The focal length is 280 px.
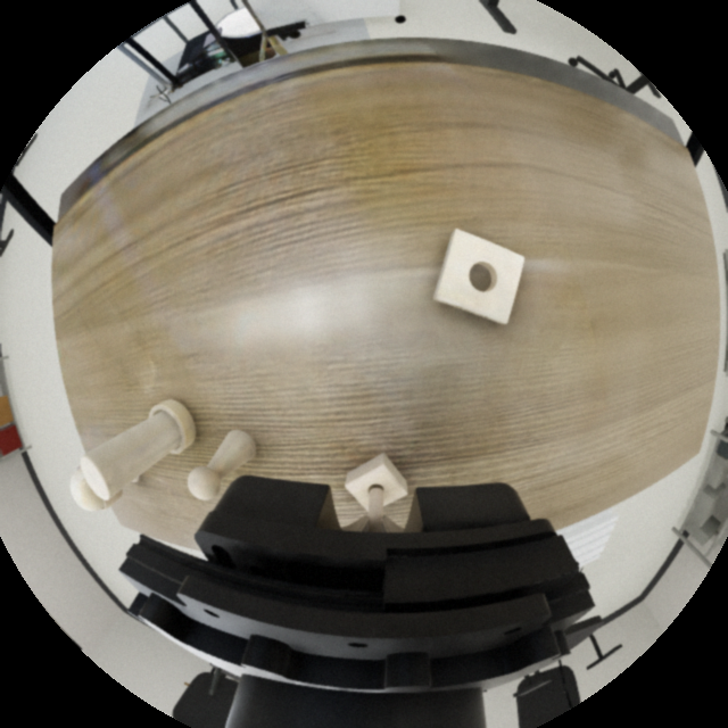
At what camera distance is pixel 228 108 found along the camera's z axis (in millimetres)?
130

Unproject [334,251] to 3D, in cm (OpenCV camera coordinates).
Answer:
(-1.7, -6.5, 15.1)

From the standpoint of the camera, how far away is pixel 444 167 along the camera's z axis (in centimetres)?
13.5

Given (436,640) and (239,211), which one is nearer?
(436,640)

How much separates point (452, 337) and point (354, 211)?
0.308 ft

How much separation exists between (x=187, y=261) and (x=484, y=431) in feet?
0.762

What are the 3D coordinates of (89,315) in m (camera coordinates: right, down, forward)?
(-0.264, -0.046, 0.170)

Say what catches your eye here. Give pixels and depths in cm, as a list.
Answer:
- small wooden block (362,484): 16.2 cm
- larger wooden block (454,263): 13.9 cm
- thick wooden cylinder (109,463): 9.9 cm
- wooden ring (190,429): 17.2 cm

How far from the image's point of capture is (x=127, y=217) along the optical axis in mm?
150

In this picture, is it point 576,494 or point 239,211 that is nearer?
point 239,211

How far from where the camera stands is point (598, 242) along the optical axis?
135mm

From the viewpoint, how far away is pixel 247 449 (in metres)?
0.169

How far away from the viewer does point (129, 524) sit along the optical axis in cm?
22.4

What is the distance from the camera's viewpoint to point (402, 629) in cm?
2.1

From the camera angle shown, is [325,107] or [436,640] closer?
[436,640]

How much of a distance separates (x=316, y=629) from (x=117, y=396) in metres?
0.274

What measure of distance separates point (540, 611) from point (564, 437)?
195 millimetres

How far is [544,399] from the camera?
16.0 centimetres
